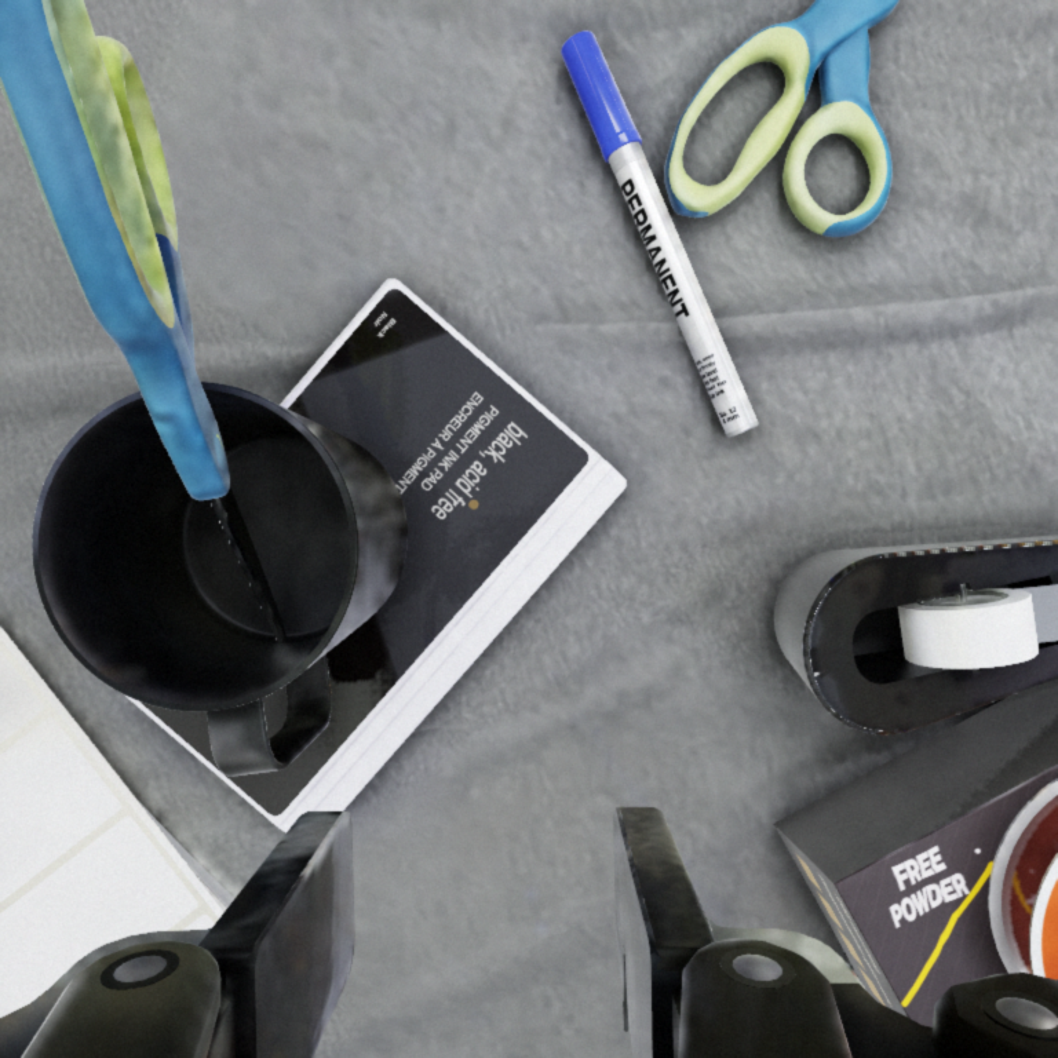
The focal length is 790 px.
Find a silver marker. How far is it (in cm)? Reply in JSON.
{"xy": [683, 291], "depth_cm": 30.5}
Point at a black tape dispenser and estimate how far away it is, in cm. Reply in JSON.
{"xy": [977, 602], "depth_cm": 26.6}
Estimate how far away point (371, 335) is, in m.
0.302
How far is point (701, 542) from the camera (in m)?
0.323
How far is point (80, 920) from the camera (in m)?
0.321
